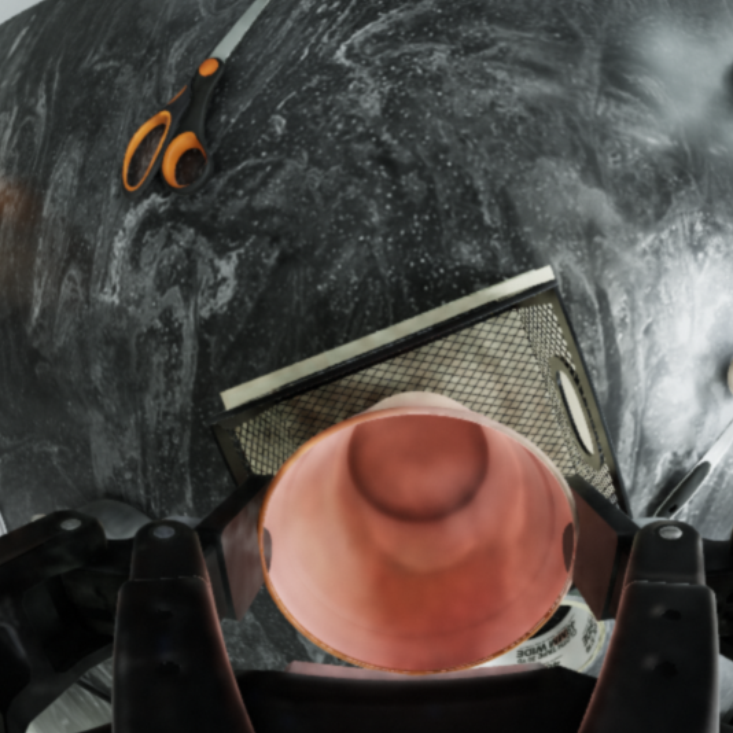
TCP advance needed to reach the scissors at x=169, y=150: 10.8 cm
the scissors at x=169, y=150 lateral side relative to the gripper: left
